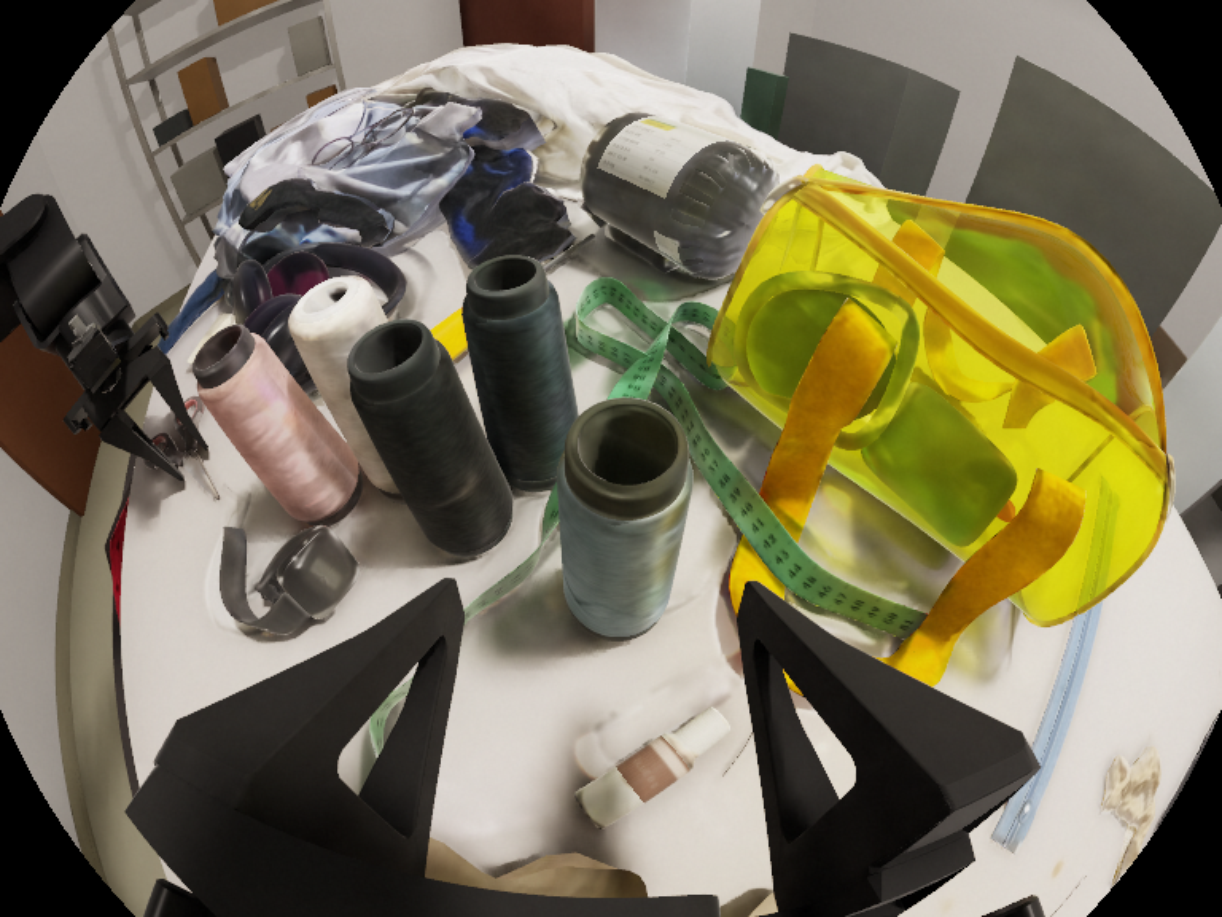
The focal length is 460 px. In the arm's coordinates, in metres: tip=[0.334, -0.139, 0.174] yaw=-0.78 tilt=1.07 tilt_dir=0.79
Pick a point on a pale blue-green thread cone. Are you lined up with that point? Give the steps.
Pale blue-green thread cone: pixel (608, 546)
Going straight down, the gripper lands at: (602, 663)
Gap right in the image ≈ 0.001 m
Gap up in the image ≈ 0.016 m
Image right, in the arm's axes = (cos(yaw), sin(yaw)) = (cos(-0.78), sin(-0.78)) = (0.711, -0.703)
Image up, in the arm's axes = (-sin(yaw), cos(yaw)) = (0.703, 0.711)
Move = gap right * image right + gap up * image up = 0.001 * (0.711, -0.703) + 0.016 * (0.703, 0.711) = (0.012, 0.011) m
New position = tip + move = (0.334, -0.139) + (0.012, 0.011) = (0.346, -0.128) m
Distance to move = sqrt(0.012^2 + 0.011^2) = 0.016 m
Lined up (within 0.02 m)? 0.016 < 0.02, so yes
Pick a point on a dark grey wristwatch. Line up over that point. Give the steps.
Dark grey wristwatch: pixel (323, 583)
Going straight down, the gripper lands at: (602, 663)
Gap right in the image ≈ -0.138 m
Gap up in the image ≈ 0.023 m
Image right, in the arm's axes = (cos(yaw), sin(yaw)) = (cos(-0.78), sin(-0.78)) = (0.711, -0.703)
Image up, in the arm's axes = (-sin(yaw), cos(yaw)) = (0.703, 0.711)
Move = gap right * image right + gap up * image up = -0.138 * (0.711, -0.703) + 0.023 * (0.703, 0.711) = (-0.082, 0.113) m
New position = tip + move = (0.334, -0.139) + (-0.082, 0.113) = (0.252, -0.026) m
Distance to move = sqrt((-0.082)^2 + 0.113^2) = 0.140 m
Lined up to begin with (within 0.02 m)? 0.140 >= 0.02, so no
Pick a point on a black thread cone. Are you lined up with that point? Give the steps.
Black thread cone: pixel (404, 409)
Going straight down, the gripper lands at: (602, 663)
Gap right in the image ≈ -0.063 m
Gap up in the image ≈ 0.057 m
Image right, in the arm's axes = (cos(yaw), sin(yaw)) = (cos(-0.78), sin(-0.78)) = (0.711, -0.703)
Image up, in the arm's axes = (-sin(yaw), cos(yaw)) = (0.703, 0.711)
Move = gap right * image right + gap up * image up = -0.063 * (0.711, -0.703) + 0.057 * (0.703, 0.711) = (-0.005, 0.085) m
New position = tip + move = (0.334, -0.139) + (-0.005, 0.085) = (0.329, -0.054) m
Distance to move = sqrt((-0.005)^2 + 0.085^2) = 0.085 m
Lined up (within 0.02 m)? 0.085 >= 0.02, so no
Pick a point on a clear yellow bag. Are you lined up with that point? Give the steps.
Clear yellow bag: pixel (1025, 333)
Going straight down, the gripper lands at: (602, 663)
Gap right in the image ≈ 0.234 m
Gap up in the image ≈ 0.123 m
Image right, in the arm's axes = (cos(yaw), sin(yaw)) = (cos(-0.78), sin(-0.78)) = (0.711, -0.703)
Image up, in the arm's axes = (-sin(yaw), cos(yaw)) = (0.703, 0.711)
Move = gap right * image right + gap up * image up = 0.234 * (0.711, -0.703) + 0.123 * (0.703, 0.711) = (0.253, -0.077) m
New position = tip + move = (0.334, -0.139) + (0.253, -0.077) = (0.587, -0.216) m
Distance to move = sqrt(0.253^2 + (-0.077)^2) = 0.264 m
Lined up (within 0.02 m)? 0.264 >= 0.02, so no
